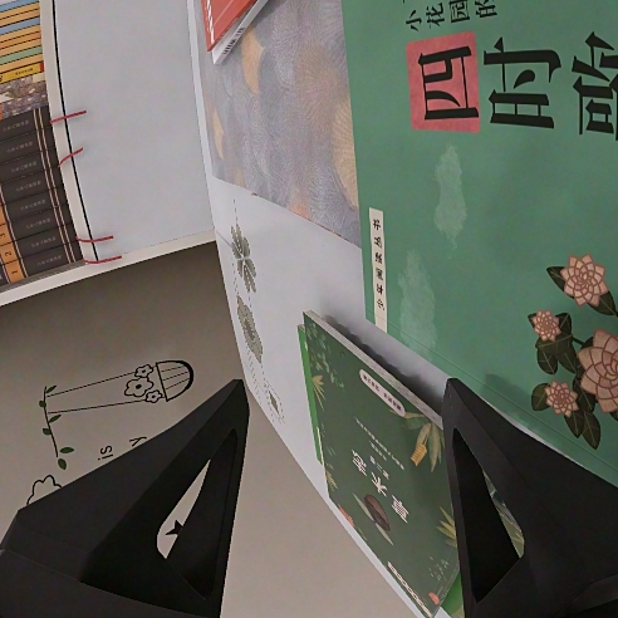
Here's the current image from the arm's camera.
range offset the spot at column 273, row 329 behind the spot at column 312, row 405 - 0.080 meters.
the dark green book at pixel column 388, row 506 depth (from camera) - 0.254 meters.
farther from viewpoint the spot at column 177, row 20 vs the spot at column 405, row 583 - The spot at column 177, row 20.
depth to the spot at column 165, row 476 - 0.066 meters.
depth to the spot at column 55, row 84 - 0.368 meters.
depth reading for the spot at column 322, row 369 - 0.278 meters.
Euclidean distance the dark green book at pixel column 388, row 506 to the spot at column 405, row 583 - 0.099 meters.
